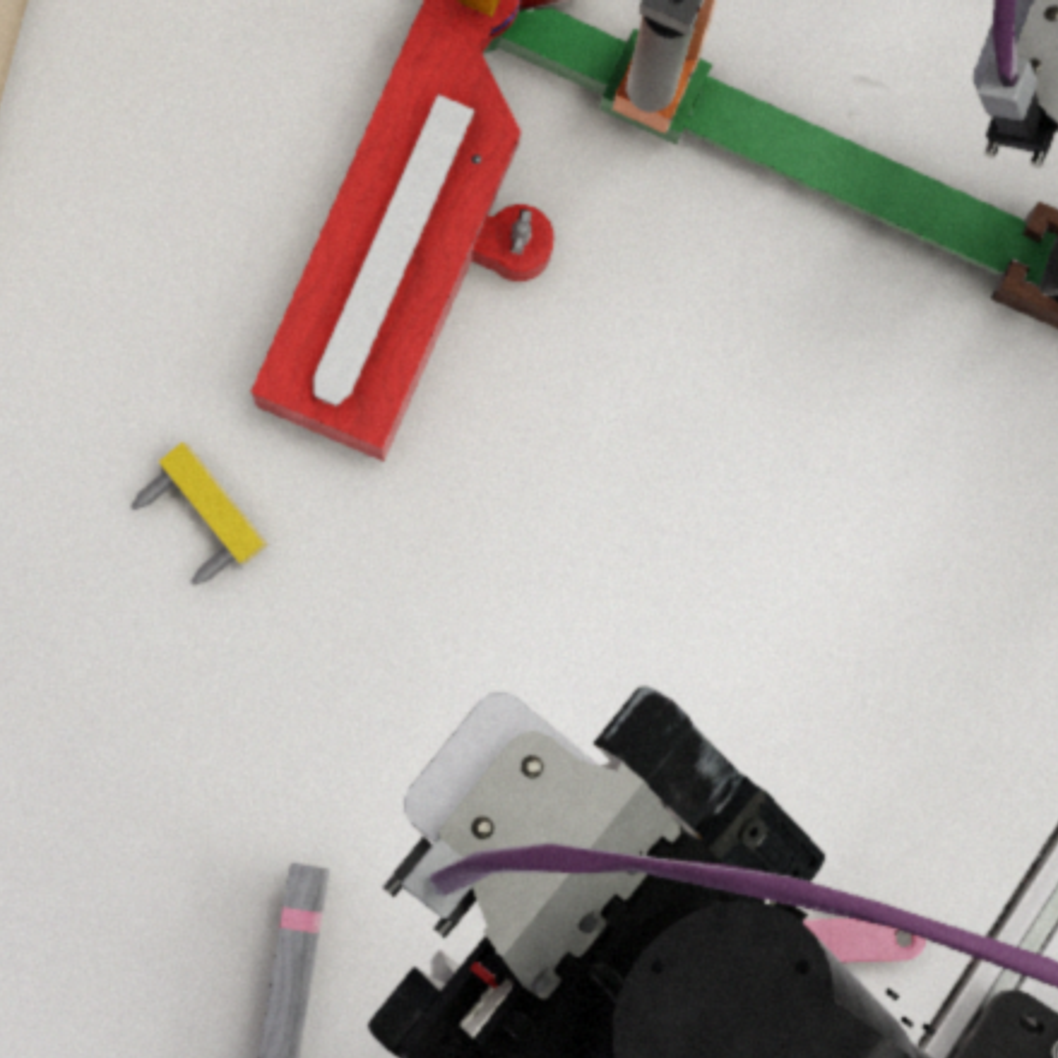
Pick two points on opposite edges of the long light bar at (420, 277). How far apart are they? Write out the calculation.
Actual size ≈ 15.8 cm
Endpoints: (346, 446), (502, 93)
Apparent size = √((502 − 346)² + (446 − 93)²) = 386 px
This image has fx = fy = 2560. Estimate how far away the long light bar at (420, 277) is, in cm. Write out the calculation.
Depth = focal length × actual size / apparent size = 2560 × 15.8 / 386 = 104.8 cm
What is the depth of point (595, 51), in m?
1.06
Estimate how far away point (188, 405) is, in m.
1.06
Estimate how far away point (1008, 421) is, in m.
1.07
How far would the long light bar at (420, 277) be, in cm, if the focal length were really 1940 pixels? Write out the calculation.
Depth = focal length × actual size / apparent size = 1940 × 15.8 / 386 = 79.4 cm
